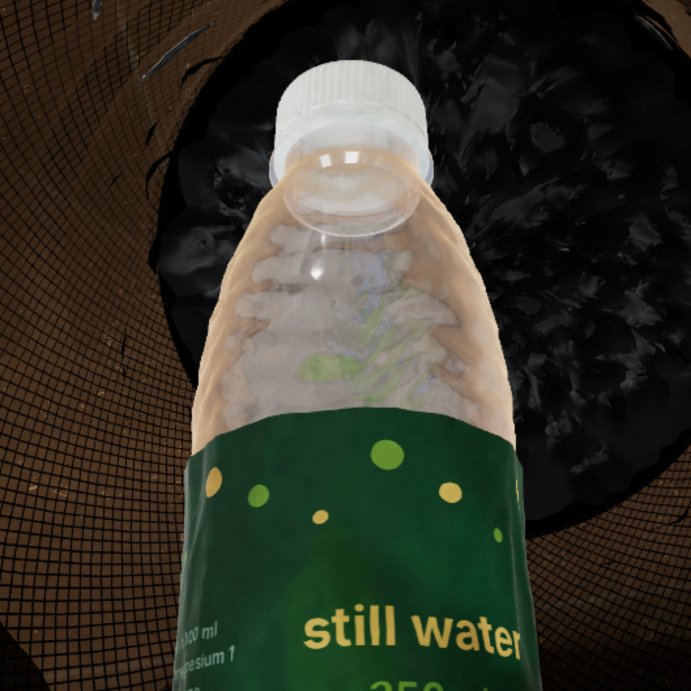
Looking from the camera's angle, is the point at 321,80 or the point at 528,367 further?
the point at 528,367

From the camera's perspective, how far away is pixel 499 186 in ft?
0.981

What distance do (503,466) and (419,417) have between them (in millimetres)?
16

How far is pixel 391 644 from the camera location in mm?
124

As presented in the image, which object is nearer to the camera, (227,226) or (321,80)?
(321,80)

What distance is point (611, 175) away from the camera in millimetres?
287

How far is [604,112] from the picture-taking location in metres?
0.280

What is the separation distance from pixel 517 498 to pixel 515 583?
0.047ft

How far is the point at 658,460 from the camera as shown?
0.294 metres

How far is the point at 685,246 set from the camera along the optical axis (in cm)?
28.5

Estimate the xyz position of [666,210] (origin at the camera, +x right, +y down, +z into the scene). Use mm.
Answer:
(92, -38, 281)

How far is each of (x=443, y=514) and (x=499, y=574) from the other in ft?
0.039

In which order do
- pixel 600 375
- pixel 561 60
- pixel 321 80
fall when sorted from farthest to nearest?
pixel 600 375 → pixel 561 60 → pixel 321 80

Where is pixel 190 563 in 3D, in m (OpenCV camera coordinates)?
(-0.023, 0.032, 0.144)

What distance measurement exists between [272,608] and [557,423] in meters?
0.200

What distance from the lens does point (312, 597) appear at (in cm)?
12.8

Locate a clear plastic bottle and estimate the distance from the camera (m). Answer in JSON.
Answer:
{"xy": [311, 578], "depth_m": 0.129}

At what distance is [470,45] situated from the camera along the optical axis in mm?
280
